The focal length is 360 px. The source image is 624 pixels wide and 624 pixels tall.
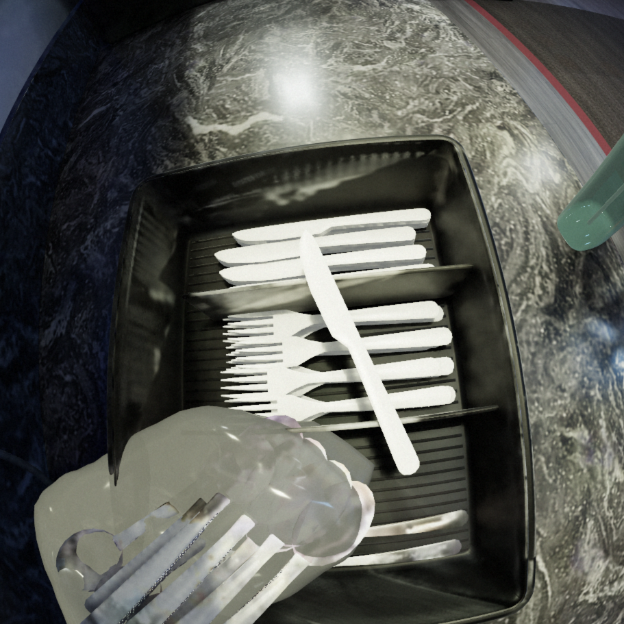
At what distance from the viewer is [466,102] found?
0.319 m

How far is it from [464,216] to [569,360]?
147 millimetres

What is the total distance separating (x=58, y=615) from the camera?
0.181 meters

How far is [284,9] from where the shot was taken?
42.6 cm

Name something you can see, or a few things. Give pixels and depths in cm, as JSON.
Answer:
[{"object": "disposable knife", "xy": [271, 233], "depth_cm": 27.4}, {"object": "pump bottle", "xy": [605, 203], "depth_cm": 19.2}, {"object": "disposable fork", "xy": [284, 407], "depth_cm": 23.7}]

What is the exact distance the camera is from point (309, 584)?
19.3cm

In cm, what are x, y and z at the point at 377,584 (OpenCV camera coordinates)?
(4.0, 17.7, 18.4)

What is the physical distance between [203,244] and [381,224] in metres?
0.152

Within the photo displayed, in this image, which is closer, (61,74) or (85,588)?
(85,588)

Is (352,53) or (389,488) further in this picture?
(352,53)

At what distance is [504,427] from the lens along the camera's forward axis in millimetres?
171

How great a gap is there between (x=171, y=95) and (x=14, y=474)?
0.460 m

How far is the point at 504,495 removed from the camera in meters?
0.165

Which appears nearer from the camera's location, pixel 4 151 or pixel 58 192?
pixel 4 151

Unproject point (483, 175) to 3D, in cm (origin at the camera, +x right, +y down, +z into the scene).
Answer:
(15.7, -12.6, 28.8)

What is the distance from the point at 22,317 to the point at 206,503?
0.285 m

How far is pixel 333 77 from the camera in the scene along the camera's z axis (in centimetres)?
35.1

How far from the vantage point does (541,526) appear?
7.79 inches
